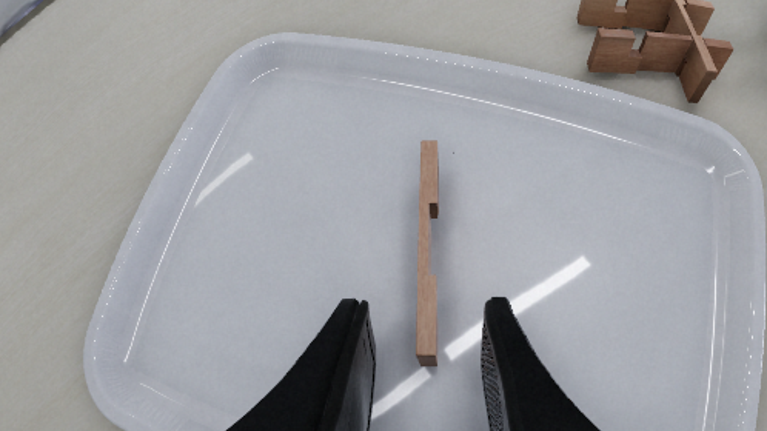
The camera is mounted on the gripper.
- required lateral move for the spot at pixel (242, 68): left
- the spot at pixel (399, 134) lateral displacement relative to the gripper: 1.3 centimetres left
- forward reach from the fingertips to the notched wooden stick @ (602, 6): 14.8 centimetres
- TCP to the spot at pixel (458, 342) along tool axis: 1.5 centimetres
- left/right shift for the notched wooden stick @ (602, 6): 8.7 centimetres right
- the spot at pixel (458, 342) offset from gripper (L/R): 1.0 centimetres right
- TCP approach offset of the spot at pixel (399, 134): 8.8 centimetres
